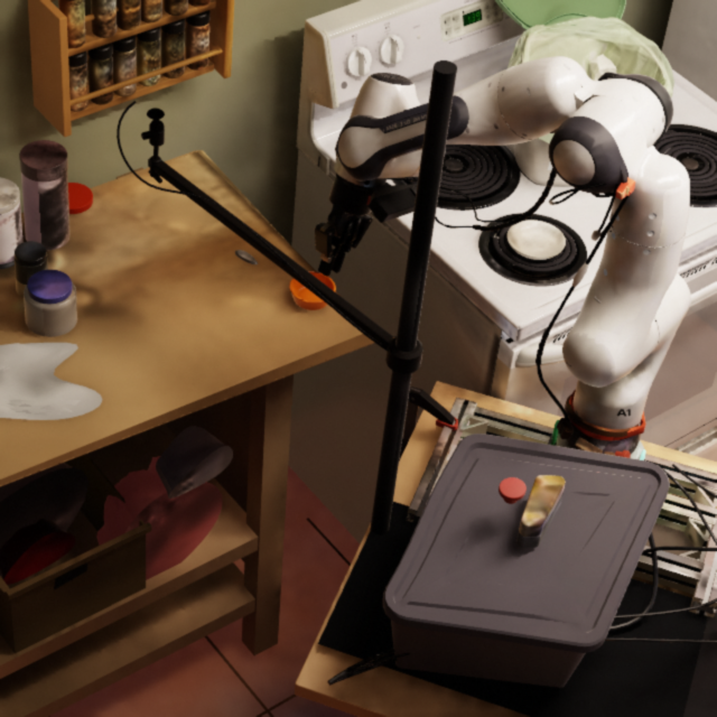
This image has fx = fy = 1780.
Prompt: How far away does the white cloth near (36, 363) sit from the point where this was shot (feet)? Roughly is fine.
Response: 9 ft from the camera.

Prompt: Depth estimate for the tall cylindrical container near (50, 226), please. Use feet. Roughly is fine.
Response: I'd say 10 ft.

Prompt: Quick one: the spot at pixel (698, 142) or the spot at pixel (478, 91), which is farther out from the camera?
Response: The spot at pixel (698, 142) is more distant.

